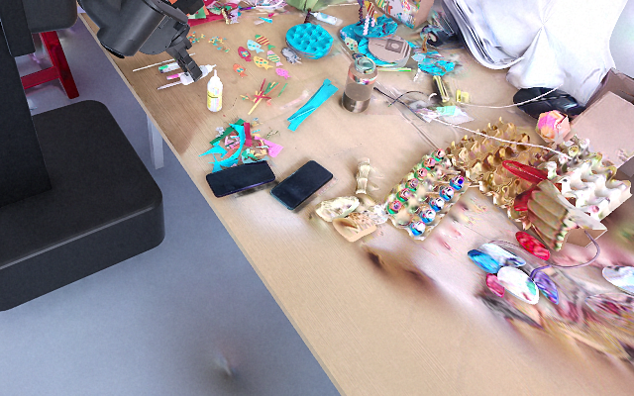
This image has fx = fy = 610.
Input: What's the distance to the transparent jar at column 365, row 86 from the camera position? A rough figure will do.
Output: 167 centimetres or so.
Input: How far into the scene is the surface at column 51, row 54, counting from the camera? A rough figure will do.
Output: Maybe 246 centimetres.
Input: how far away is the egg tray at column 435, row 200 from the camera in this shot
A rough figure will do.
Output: The depth is 153 centimetres.
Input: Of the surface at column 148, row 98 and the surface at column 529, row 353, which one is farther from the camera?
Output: My answer is the surface at column 148, row 98.
